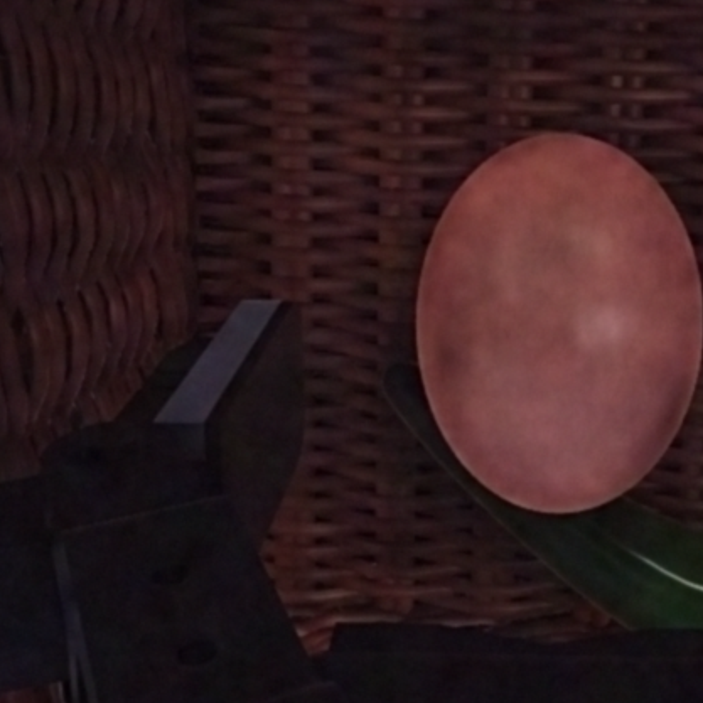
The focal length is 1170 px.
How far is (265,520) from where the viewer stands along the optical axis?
14.3 centimetres

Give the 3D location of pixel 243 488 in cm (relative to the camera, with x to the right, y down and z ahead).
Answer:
(-1.1, 1.4, 13.1)

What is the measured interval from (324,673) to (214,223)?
134 mm

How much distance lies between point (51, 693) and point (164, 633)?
129mm

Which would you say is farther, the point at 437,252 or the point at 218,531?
the point at 437,252

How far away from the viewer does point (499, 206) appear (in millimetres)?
159

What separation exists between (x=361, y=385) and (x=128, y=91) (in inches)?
2.60

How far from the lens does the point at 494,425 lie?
165mm

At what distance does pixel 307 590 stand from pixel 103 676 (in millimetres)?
156

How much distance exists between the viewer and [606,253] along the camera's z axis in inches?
6.08

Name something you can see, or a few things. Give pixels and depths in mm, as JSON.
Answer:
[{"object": "pinkish brown egg", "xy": [602, 305], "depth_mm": 155}]

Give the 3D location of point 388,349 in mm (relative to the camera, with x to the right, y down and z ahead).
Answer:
(7, -1, 208)

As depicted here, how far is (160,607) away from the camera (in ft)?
0.272

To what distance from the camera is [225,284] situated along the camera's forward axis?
0.211 meters

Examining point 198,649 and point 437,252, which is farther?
point 437,252

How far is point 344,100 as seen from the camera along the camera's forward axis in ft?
0.635

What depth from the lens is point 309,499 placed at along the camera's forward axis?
0.223m
